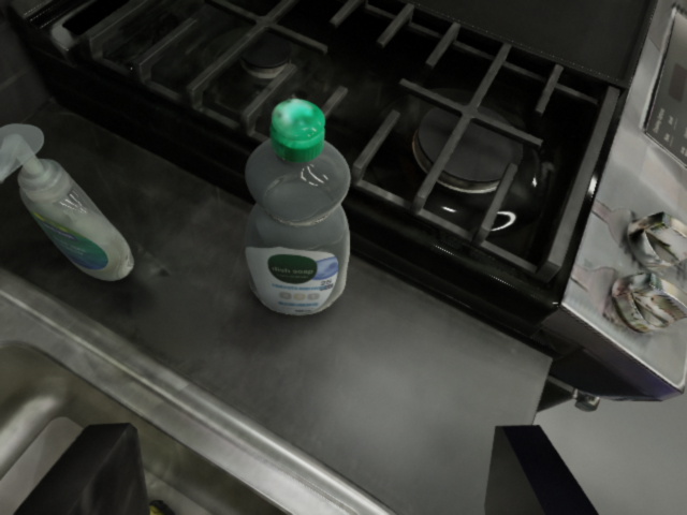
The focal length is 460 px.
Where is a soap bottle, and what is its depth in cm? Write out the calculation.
Pixel: (287, 276)
Opposite edges: (246, 226), (348, 227)
Apparent span = sqrt((348 - 246)**2 + (227 - 226)**2) = 102 px
True span ~ 7.4 cm
Distance from the camera = focal length * true span / apparent span = 460 * 7.4 / 102 = 33.4 cm
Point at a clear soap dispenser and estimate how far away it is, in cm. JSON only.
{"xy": [78, 245], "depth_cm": 38.0}
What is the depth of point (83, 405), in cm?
49.3
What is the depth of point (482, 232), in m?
0.379
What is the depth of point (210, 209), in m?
0.487
